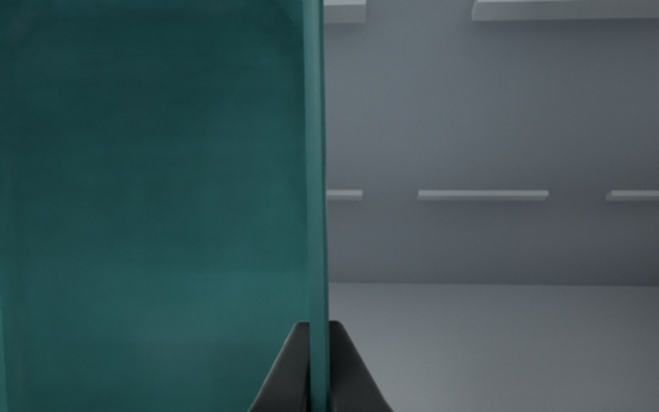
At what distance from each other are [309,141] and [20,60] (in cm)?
20.6

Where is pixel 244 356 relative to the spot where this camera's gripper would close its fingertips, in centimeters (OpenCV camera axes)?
(-3.5, 3.8, 11.9)

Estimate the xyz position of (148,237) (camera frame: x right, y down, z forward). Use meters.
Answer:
(-0.080, 0.014, 0.228)

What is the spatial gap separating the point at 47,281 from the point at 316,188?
202 millimetres

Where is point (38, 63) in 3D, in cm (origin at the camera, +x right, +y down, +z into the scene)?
(-12.7, -6.2, 22.5)

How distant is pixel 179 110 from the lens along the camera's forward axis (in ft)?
0.733

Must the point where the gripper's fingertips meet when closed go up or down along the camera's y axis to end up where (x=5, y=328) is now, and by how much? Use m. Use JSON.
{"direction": "down", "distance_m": 0.025}

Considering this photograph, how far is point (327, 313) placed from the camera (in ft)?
0.258

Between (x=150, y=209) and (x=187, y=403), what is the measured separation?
8.9 centimetres

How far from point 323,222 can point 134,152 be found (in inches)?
6.81

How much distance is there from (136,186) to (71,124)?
0.039 meters

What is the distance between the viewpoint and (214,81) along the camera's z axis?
222 mm

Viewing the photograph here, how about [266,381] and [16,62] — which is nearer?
[266,381]

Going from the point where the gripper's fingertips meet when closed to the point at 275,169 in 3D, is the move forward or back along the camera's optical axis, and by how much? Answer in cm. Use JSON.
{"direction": "forward", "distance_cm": 11.2}

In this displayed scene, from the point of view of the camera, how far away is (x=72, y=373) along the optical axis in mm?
234

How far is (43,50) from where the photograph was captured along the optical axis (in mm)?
224

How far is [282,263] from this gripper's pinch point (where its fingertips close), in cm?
11.6

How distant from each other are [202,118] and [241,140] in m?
0.019

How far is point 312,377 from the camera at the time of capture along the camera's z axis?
0.079 meters

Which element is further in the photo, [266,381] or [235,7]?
[235,7]

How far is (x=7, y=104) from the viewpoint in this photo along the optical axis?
22.6 centimetres

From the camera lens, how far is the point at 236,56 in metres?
0.221

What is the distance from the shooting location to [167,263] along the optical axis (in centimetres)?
22.8

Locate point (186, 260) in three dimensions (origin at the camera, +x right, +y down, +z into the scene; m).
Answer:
(-0.063, 0.024, 0.228)

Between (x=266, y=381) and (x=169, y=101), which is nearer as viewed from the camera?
(x=266, y=381)
